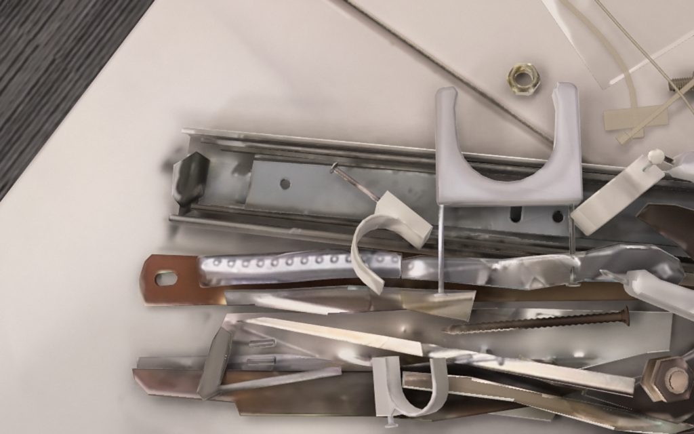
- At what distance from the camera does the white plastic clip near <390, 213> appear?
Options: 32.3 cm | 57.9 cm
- 32.3 cm
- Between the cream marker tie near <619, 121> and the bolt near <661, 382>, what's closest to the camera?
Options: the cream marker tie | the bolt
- the bolt
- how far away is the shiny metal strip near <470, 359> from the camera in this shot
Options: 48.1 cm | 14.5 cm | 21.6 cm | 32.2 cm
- 32.2 cm
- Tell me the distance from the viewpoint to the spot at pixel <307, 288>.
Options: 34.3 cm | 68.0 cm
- 34.3 cm
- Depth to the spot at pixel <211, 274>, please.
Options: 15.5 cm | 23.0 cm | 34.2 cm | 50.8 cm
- 34.2 cm
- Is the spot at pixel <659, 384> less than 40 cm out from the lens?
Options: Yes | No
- Yes
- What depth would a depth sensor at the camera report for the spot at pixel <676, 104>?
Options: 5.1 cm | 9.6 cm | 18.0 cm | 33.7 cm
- 33.7 cm
